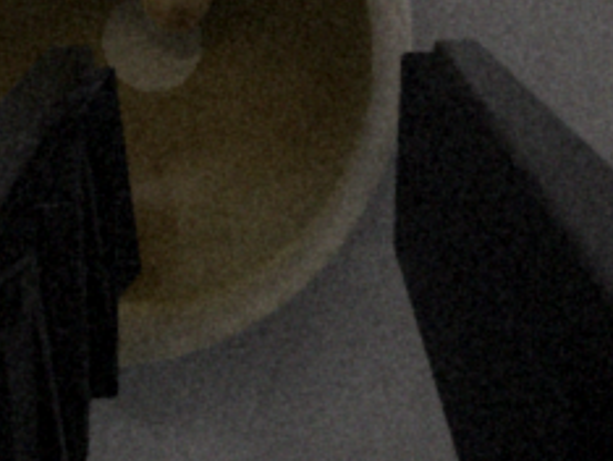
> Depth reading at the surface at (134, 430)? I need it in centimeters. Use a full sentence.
From the lens, the surface at (134, 430) is about 17.1 centimeters away.
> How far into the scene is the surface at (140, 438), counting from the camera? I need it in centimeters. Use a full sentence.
The surface at (140, 438) is at a depth of 17.1 centimeters.
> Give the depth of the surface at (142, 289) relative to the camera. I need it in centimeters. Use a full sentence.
From where the picture was taken, the surface at (142, 289) is about 14.3 centimeters away.
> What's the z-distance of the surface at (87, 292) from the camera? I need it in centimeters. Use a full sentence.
In this image, the depth of the surface at (87, 292) is roughly 6.7 centimeters.
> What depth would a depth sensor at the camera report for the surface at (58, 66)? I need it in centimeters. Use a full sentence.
The distance from the camera to the surface at (58, 66) is 7.6 centimeters.
